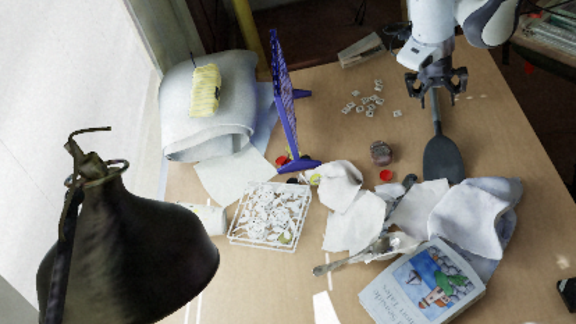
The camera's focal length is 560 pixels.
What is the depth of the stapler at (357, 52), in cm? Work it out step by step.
Actual span ≈ 13.0 cm
Edges: (339, 62), (381, 41)
Span in pixels = √((381 - 339)² + (62 - 41)²) = 47 px
Depth = focal length · actual span / span in pixels = 560 · 13.0 / 47 = 154.9 cm
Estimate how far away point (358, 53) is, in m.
1.587
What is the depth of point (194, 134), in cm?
141.6
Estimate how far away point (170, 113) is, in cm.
150.3
